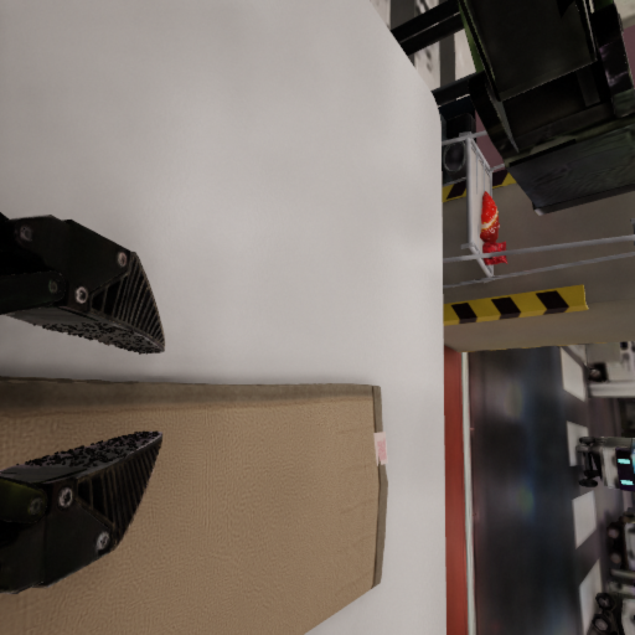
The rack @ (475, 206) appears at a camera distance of 192.9 cm.
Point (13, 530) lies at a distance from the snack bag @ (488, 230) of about 202.3 cm.
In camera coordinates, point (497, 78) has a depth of 9.0 cm.
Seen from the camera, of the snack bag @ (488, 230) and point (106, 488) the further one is the snack bag @ (488, 230).
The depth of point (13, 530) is 10.6 cm.
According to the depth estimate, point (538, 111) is 9.9 cm from the camera.
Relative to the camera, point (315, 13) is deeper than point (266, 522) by 13.3 cm.
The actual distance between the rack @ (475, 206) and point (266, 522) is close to 187.9 cm.
